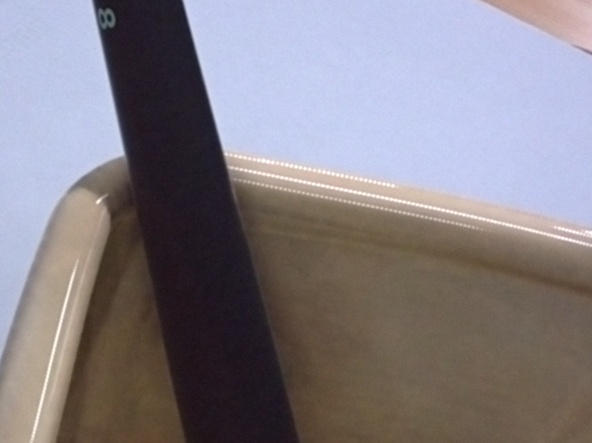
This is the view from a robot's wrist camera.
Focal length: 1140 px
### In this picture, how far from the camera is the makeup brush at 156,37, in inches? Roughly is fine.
4 inches.

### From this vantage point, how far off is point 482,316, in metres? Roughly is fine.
0.14 metres.

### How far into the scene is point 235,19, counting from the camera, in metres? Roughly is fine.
0.37 metres.

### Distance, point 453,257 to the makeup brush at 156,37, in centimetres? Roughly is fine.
4 centimetres.

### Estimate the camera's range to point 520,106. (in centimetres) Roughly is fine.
37 centimetres.

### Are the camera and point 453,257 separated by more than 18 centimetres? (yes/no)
No.

